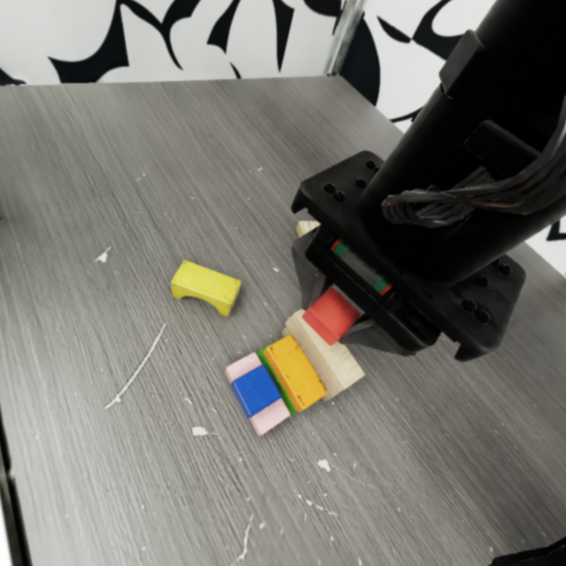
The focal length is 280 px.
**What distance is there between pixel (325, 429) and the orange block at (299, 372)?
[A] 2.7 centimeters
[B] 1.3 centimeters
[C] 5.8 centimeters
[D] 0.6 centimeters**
C

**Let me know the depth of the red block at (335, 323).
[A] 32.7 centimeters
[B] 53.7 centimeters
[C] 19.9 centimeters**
C

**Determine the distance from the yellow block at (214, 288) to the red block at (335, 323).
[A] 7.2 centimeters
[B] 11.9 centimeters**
B

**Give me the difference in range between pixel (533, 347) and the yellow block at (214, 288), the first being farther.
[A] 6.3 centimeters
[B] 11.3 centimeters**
B

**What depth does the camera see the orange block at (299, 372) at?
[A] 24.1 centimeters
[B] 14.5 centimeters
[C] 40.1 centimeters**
A

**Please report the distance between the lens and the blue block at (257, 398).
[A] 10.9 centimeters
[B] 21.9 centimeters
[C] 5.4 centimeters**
B

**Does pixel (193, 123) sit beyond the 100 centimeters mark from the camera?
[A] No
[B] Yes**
A

